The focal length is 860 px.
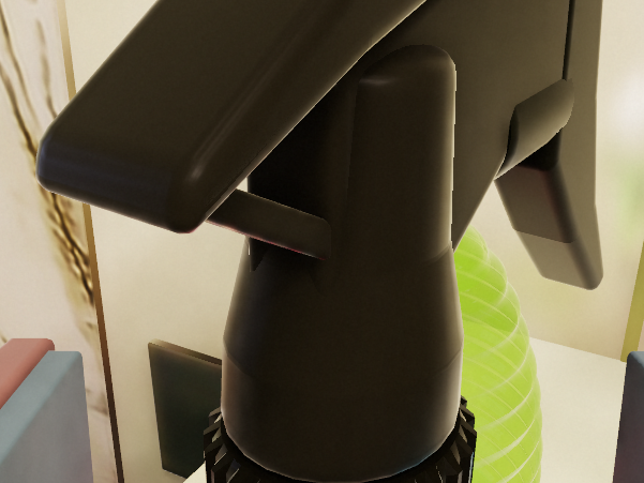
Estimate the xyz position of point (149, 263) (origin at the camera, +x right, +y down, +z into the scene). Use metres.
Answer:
(-0.097, 0.013, 0.485)

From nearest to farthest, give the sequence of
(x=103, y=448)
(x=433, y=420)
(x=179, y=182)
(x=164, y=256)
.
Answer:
(x=179, y=182)
(x=433, y=420)
(x=164, y=256)
(x=103, y=448)

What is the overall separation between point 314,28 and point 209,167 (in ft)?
0.042

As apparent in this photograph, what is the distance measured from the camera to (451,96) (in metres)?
0.075

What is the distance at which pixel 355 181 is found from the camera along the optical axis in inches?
2.83

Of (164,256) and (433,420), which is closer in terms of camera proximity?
(433,420)

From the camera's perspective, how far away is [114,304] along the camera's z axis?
1.683 feet

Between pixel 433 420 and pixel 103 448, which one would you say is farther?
pixel 103 448

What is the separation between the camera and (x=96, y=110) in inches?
2.36

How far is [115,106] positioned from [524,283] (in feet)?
1.088

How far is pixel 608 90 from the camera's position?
0.329m

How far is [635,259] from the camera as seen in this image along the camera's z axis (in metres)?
0.346

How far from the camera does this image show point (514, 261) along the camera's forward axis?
0.373 meters

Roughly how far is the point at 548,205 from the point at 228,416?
0.057 m

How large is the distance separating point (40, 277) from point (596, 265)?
1.500 feet

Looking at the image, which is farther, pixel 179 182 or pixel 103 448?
pixel 103 448

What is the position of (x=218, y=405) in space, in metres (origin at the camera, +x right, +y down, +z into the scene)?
(-0.059, 0.094, 0.487)

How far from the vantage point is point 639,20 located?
1.037 feet

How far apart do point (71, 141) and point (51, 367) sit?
0.027m

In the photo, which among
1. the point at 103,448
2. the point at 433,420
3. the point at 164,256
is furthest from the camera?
the point at 103,448

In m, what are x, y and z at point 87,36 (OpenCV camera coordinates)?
(-0.120, -0.104, 0.449)

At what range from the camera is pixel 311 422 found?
0.254 ft

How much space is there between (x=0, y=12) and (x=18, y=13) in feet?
0.045
